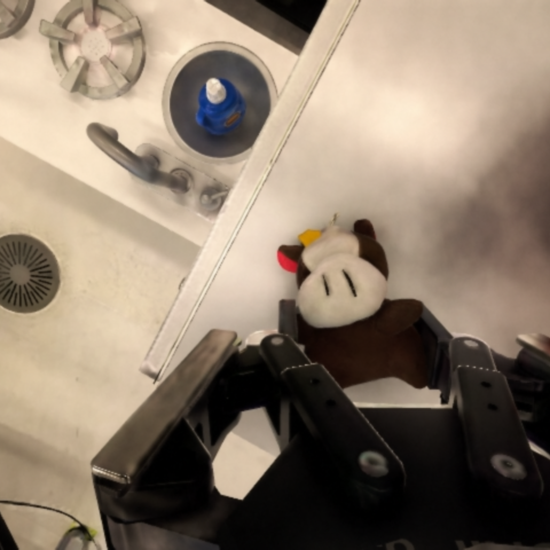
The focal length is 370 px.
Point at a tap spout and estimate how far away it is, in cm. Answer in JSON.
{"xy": [123, 158], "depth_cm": 38.0}
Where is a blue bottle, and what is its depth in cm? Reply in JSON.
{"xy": [217, 114], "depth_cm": 49.3}
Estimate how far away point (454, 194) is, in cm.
16.5
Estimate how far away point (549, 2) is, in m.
0.150
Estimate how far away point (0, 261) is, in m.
1.030
